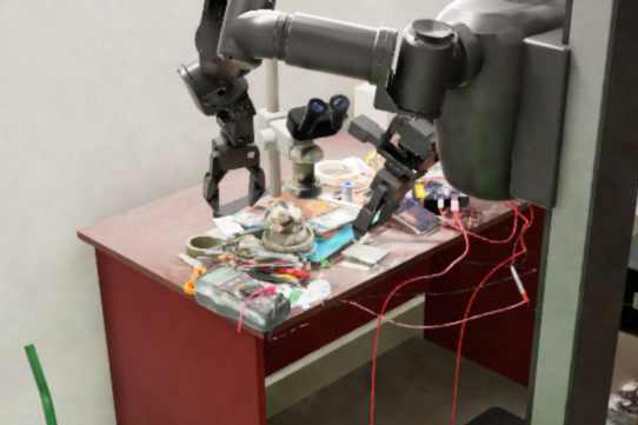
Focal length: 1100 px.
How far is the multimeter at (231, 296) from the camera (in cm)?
212.2
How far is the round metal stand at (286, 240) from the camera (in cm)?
222.0
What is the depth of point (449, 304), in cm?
332.1
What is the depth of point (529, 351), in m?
3.151
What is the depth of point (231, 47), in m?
1.761
